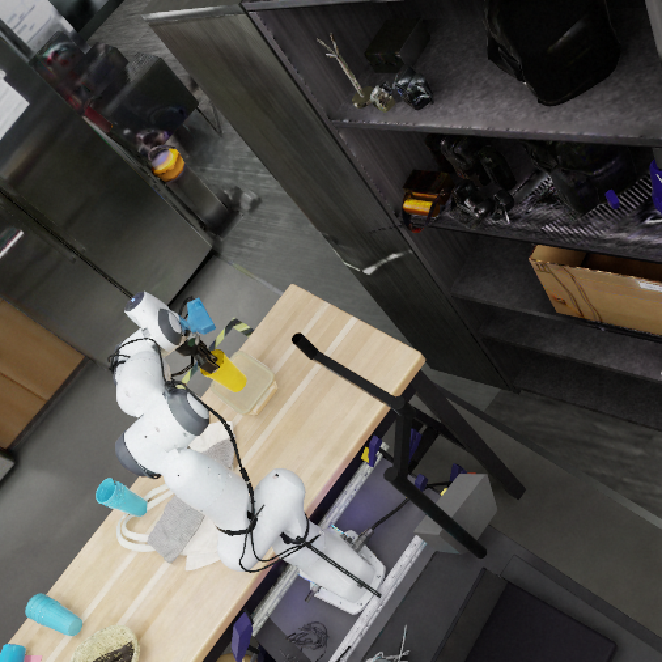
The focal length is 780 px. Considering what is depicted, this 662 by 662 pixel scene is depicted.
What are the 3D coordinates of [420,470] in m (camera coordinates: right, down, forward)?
(0.352, 0.548, 3.081)

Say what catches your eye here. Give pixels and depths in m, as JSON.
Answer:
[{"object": "yellow cup", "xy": [225, 377], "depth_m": 2.218}, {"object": "gray cloth", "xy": [181, 520], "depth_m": 2.209}, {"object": "blue cups", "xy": [127, 501], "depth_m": 2.257}]

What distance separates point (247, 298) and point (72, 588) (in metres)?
2.077

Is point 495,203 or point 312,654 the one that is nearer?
point 312,654

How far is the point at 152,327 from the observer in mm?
1941

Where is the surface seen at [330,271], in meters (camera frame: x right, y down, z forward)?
(-0.003, -0.300, 3.944)

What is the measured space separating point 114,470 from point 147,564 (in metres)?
1.831

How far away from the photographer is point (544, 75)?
1558 millimetres

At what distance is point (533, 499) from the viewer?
2791 millimetres

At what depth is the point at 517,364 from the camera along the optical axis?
297.5 cm

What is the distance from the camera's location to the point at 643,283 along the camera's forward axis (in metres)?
1.906

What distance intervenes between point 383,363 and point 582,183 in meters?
0.701

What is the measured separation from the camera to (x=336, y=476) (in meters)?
2.082

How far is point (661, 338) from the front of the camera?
2.082 meters

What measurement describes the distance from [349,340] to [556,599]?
0.928m

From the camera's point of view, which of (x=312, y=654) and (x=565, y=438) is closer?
(x=312, y=654)

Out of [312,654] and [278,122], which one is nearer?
[312,654]

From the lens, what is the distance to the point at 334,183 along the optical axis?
2273mm
